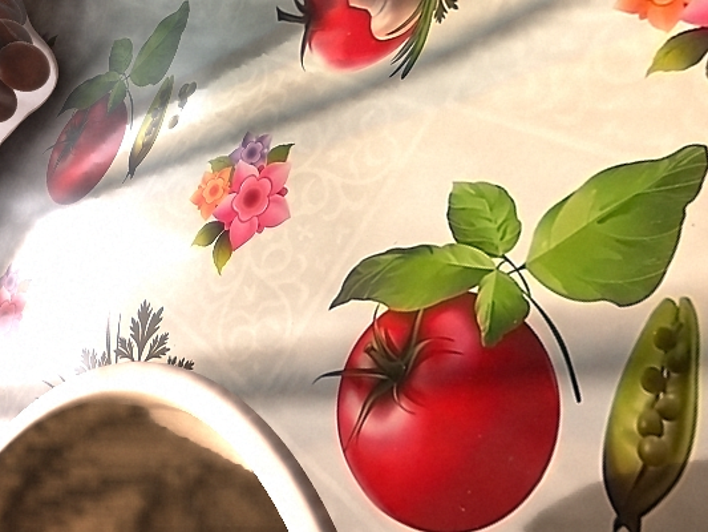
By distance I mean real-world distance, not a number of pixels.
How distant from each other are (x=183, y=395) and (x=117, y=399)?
0.078ft

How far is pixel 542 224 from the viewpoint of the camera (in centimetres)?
16.8

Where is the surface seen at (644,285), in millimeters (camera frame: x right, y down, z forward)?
(77, 5, 148)

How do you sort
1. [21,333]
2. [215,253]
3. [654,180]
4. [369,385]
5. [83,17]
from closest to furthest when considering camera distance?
[654,180], [369,385], [215,253], [21,333], [83,17]

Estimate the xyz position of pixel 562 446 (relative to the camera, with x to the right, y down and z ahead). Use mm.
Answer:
(55, 47, 147)

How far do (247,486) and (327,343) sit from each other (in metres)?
0.063

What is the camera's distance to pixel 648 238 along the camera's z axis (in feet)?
0.497

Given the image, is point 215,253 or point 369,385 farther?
point 215,253

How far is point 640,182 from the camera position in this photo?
157 millimetres

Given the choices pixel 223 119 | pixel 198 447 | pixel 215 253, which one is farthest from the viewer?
pixel 223 119

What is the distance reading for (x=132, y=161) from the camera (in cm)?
28.7

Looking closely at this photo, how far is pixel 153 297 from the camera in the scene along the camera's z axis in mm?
247

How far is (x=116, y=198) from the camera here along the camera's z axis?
28.4 cm

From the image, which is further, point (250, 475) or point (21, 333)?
point (21, 333)

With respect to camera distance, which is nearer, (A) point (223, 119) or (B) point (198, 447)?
(B) point (198, 447)

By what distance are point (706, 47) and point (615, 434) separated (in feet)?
0.360

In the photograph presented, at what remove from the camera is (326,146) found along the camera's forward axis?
0.221 meters

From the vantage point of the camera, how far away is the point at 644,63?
165mm

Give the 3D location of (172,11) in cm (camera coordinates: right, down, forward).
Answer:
(-10.2, -14.2, 30.5)

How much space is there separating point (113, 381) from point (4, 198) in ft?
0.973

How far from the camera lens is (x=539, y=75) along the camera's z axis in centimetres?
18.2
